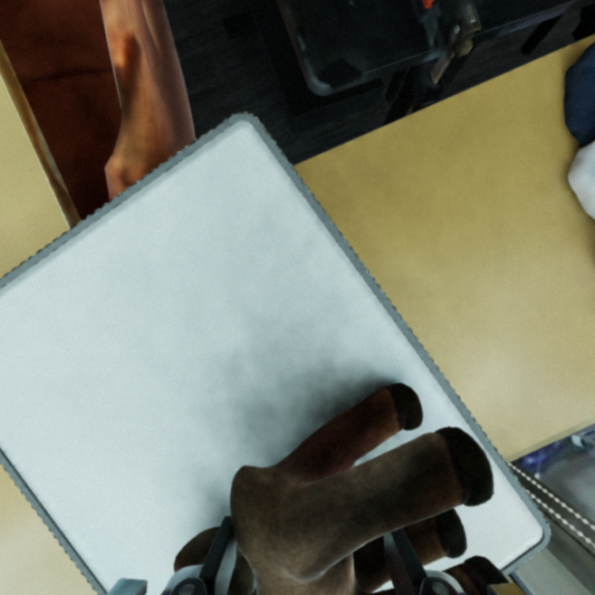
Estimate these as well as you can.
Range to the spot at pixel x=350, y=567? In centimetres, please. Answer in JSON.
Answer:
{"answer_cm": 12.5}
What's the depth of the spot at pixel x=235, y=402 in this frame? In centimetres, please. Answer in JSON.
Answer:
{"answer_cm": 17.7}
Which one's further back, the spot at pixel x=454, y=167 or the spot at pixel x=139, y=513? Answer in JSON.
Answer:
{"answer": "spot at pixel x=454, y=167"}
